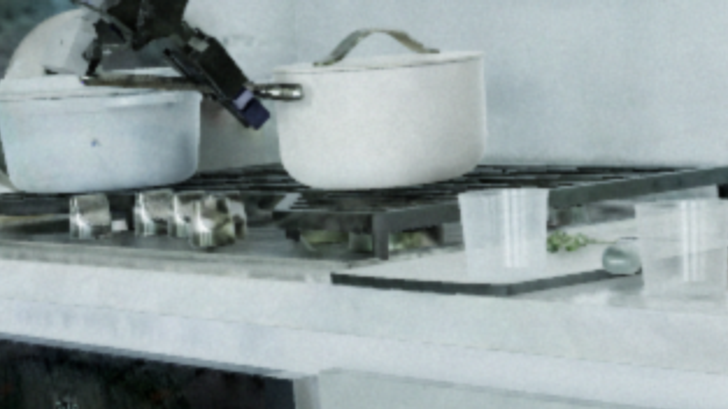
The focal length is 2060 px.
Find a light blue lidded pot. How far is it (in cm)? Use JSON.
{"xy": [163, 152], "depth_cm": 232.1}
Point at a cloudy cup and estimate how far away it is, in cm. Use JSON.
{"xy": [512, 228], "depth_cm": 154.9}
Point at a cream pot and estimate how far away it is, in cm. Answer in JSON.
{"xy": [333, 122], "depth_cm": 188.2}
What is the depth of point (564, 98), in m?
2.31
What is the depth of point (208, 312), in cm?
182.7
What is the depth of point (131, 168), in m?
2.30
